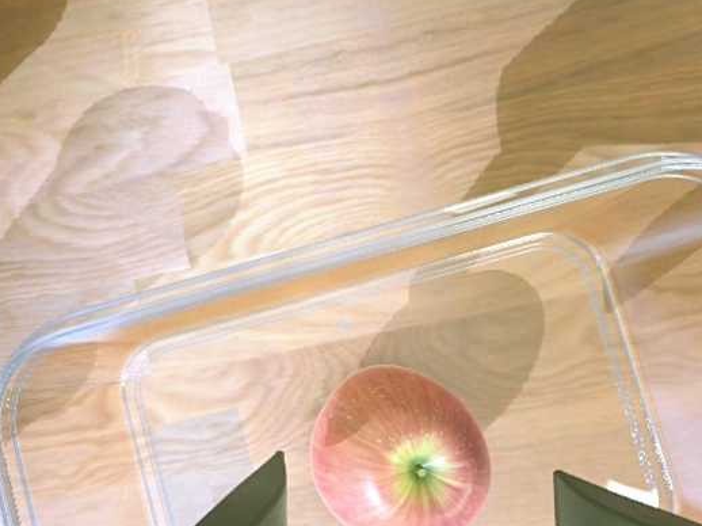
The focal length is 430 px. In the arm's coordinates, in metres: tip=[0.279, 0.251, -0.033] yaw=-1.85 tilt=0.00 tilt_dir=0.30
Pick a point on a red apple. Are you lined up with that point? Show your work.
Red apple: at (388, 457)
Where the gripper would land: (413, 481)
Error right in the image ≈ -0.009 m
Error up in the image ≈ 0.010 m
Image right, in the arm's axes = (cos(yaw), sin(yaw)) = (cos(-1.85), sin(-1.85)) = (-0.276, -0.961)
Image up, in the arm's axes = (-sin(yaw), cos(yaw)) = (0.961, -0.276)
Move = error right × image right + error up × image up = -0.009 × (-0.276, -0.961) + 0.010 × (0.961, -0.276) = (0.012, 0.006) m
Goal = tip + move = (0.279, 0.251) + (0.012, 0.006) = (0.291, 0.257) m
Distance to move = √(0.012² + 0.006²) = 0.013 m
Lined up (within 0.02 m)? 0.013 < 0.02, so yes
